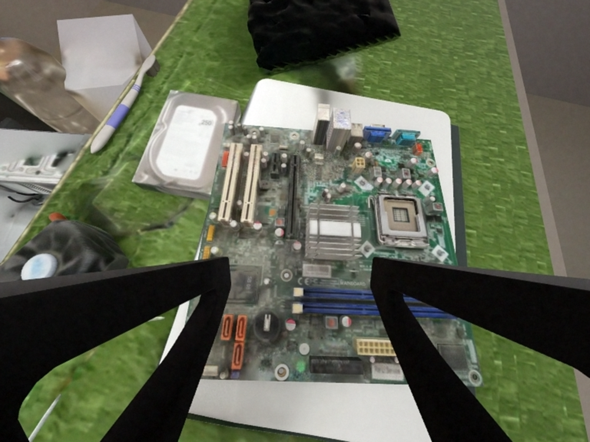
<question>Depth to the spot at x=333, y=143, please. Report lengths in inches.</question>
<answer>8.3 in</answer>
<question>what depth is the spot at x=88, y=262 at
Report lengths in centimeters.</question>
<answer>16.7 cm</answer>
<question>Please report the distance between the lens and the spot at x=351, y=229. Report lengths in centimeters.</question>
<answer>16.5 cm</answer>
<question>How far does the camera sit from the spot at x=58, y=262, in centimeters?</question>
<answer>16.4 cm</answer>
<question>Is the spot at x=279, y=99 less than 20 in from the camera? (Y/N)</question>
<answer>Y</answer>
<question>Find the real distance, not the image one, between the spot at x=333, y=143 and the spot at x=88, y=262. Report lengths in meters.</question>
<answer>0.251 m</answer>
